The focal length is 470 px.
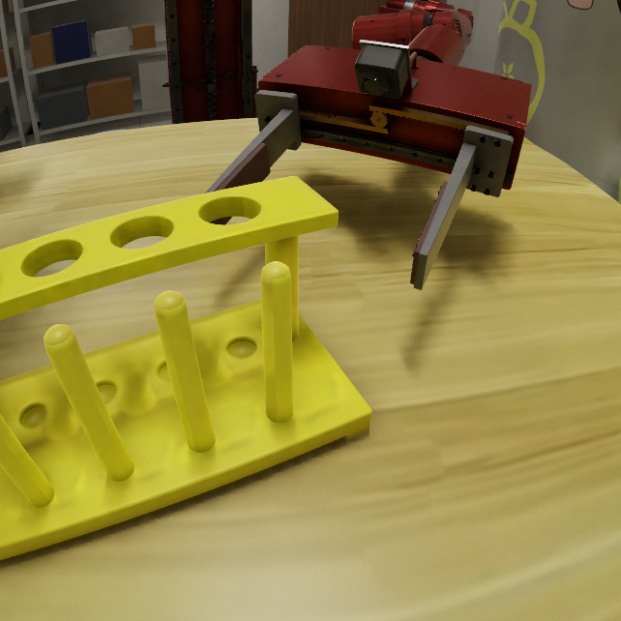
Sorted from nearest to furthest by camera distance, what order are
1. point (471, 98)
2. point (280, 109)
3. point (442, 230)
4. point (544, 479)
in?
point (544, 479), point (442, 230), point (471, 98), point (280, 109)

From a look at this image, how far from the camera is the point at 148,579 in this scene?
0.133m

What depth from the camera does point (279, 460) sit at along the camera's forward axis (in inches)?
6.56

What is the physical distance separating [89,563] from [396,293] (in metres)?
0.200

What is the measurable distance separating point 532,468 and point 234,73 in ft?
2.524

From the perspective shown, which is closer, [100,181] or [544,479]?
[544,479]

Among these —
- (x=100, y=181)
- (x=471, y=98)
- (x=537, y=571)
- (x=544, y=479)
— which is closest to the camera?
(x=537, y=571)

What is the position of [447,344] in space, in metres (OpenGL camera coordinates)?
(0.068, -0.017, -0.228)

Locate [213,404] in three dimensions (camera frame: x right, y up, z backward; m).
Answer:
(-0.038, -0.036, -0.177)

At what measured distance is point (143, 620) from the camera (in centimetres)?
12.1

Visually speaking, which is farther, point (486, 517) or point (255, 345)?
point (255, 345)

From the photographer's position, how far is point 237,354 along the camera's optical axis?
20.7 cm

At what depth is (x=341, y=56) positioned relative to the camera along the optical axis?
29.3 cm

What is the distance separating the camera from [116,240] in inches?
6.04

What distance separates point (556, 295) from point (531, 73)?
359 millimetres

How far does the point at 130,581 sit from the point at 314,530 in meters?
0.066

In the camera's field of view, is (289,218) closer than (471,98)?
Yes

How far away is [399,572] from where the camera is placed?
0.457ft

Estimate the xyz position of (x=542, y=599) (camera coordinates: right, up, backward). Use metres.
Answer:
(0.081, -0.099, -0.128)

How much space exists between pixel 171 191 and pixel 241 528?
27.9 centimetres

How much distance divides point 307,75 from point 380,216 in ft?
0.366

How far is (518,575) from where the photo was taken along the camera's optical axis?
136 mm

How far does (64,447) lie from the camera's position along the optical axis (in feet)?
0.513
